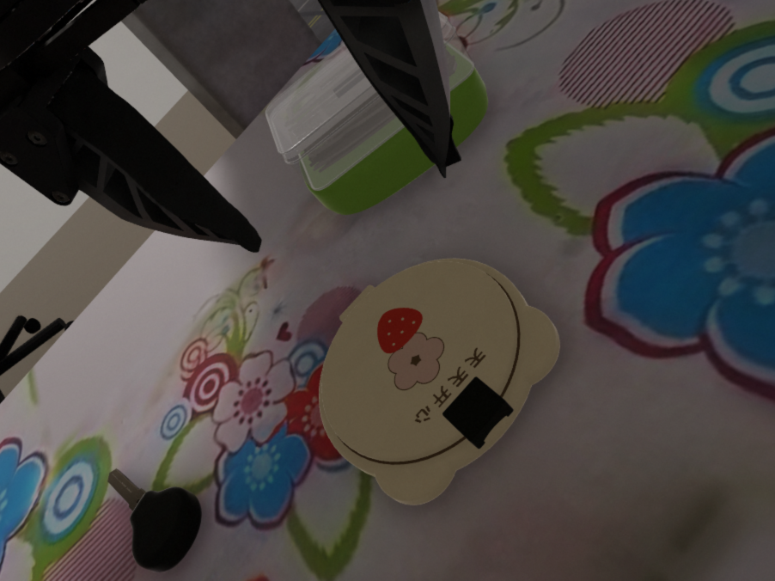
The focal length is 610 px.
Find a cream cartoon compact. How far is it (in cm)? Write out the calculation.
Location: (454, 367)
Endpoints: (344, 458), (509, 280)
Span in the image = √((509 − 344)² + (458 − 280)²) = 243 px
Physical span ≈ 7.7 cm
Depth = focal length × physical span ÷ span in the image = 610 × 7.7 ÷ 243 = 19.3 cm
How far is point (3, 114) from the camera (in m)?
0.170
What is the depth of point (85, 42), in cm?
16.4
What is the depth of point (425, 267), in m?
0.216
